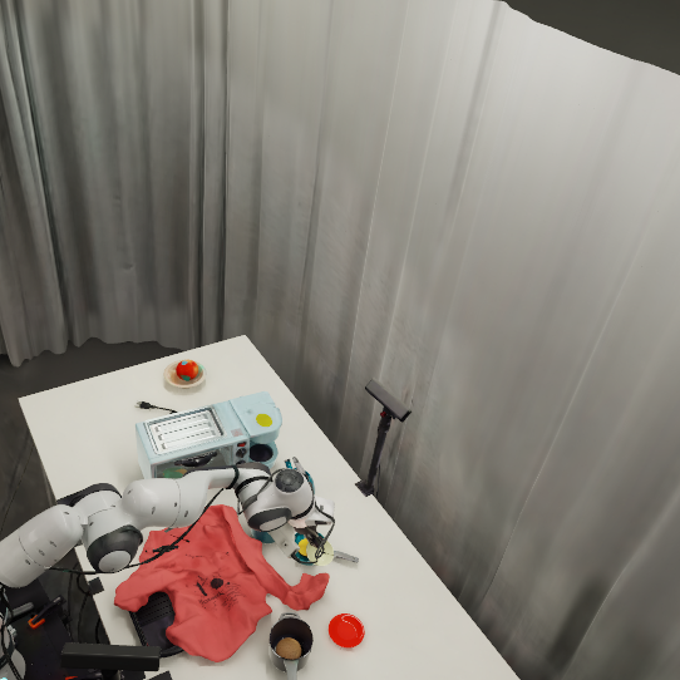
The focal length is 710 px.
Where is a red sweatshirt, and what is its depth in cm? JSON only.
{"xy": [225, 604], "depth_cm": 196.8}
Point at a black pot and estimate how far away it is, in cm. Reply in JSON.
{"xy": [287, 665], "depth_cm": 179.7}
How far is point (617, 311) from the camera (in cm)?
142.8
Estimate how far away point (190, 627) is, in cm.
188.0
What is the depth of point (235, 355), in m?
2.84
